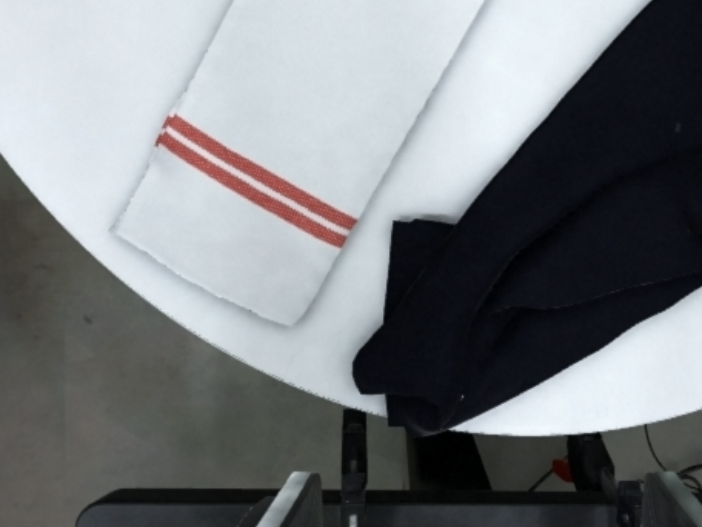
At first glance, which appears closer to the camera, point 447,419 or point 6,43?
point 447,419

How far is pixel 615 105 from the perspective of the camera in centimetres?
33.2

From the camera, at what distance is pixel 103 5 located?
36.8 cm

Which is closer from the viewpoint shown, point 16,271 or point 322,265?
point 322,265

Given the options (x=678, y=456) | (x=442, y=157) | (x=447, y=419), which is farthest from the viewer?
(x=678, y=456)

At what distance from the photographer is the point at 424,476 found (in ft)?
2.135

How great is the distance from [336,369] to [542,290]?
0.162 metres

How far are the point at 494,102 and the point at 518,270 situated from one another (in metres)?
0.123

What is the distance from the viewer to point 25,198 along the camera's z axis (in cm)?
116.6

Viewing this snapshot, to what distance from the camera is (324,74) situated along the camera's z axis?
0.355 m

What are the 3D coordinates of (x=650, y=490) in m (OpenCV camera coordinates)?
(0.077, 0.058, 0.118)

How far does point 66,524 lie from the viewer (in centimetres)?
125.4

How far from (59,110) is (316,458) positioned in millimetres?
981

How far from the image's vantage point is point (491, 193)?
34.3cm

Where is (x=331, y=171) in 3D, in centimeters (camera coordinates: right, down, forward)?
(-0.7, -6.4, 36.3)

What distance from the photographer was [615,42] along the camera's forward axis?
0.330 m

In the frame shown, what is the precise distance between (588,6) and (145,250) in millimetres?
351
